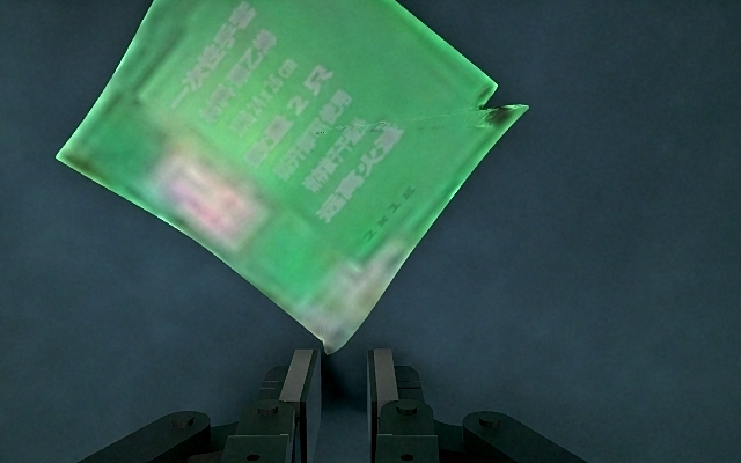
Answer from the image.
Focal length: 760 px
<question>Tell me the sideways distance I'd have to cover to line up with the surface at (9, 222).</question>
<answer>9.2 centimeters to the left</answer>
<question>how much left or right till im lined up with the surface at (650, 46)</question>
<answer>8.1 centimeters to the right</answer>
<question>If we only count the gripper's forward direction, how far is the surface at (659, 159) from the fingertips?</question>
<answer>~0.8 centimeters</answer>
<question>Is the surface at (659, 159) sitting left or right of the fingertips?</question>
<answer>right</answer>
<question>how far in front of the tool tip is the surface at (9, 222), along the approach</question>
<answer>~0.8 centimeters</answer>
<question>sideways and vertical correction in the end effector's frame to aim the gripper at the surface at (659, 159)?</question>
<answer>8.6 centimeters to the right; 6.4 centimeters up</answer>
